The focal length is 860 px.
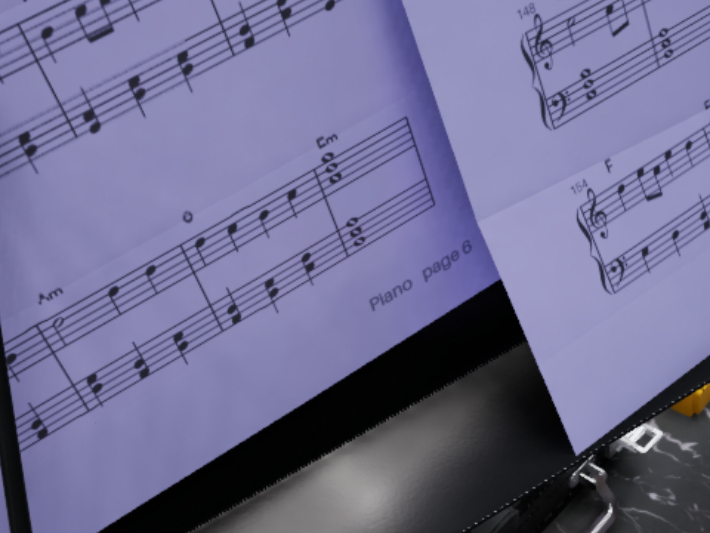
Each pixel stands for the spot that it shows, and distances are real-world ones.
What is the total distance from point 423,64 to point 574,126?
0.042 meters

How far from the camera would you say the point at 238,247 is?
0.175 metres

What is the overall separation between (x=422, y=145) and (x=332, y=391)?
62mm

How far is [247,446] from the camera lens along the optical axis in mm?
200

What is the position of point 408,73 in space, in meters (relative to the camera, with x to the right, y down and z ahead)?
(0.011, -0.041, 0.182)

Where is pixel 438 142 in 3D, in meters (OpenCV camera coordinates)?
(0.018, -0.027, 0.191)

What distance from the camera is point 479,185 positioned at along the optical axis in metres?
0.187

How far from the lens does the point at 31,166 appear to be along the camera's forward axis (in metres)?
0.149

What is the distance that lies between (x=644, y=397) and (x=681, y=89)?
73 mm

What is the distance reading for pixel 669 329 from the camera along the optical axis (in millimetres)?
215

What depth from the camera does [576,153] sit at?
198mm

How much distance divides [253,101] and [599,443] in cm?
11.2

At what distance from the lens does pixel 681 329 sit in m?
0.217

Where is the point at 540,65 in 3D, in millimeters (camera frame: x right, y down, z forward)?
(39, -43, 189)

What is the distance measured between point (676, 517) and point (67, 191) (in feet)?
2.082

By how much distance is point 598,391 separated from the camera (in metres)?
0.206

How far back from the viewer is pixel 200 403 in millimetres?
184
